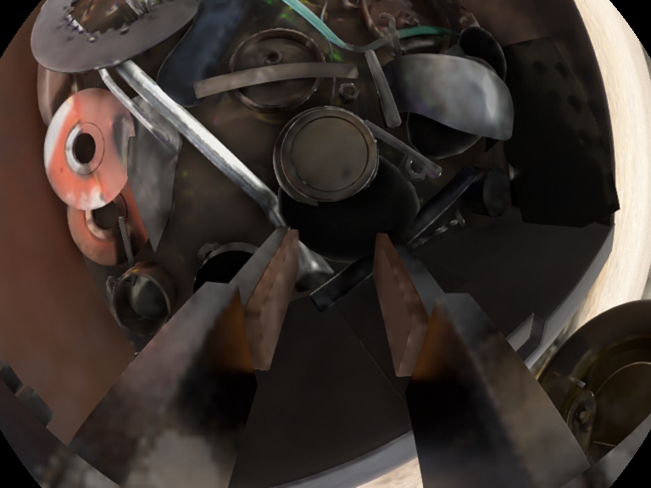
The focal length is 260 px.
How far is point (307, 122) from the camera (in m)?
0.090
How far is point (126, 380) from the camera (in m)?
0.018
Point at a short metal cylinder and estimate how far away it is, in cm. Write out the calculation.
Location: (327, 144)
Opposite edges: (274, 169), (375, 139)
Apparent size = √((375 - 274)² + (169 - 139)²) = 105 px
Real size ≈ 4.1 cm
Depth = focal length · real size / apparent size = 260 · 4.1 / 105 = 10.2 cm
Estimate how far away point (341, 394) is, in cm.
6.9
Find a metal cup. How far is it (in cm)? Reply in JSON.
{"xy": [147, 307], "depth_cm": 10.8}
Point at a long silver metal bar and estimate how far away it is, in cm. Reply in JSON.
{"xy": [175, 115], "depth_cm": 8.4}
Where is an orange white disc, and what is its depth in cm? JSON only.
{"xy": [67, 170], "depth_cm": 7.5}
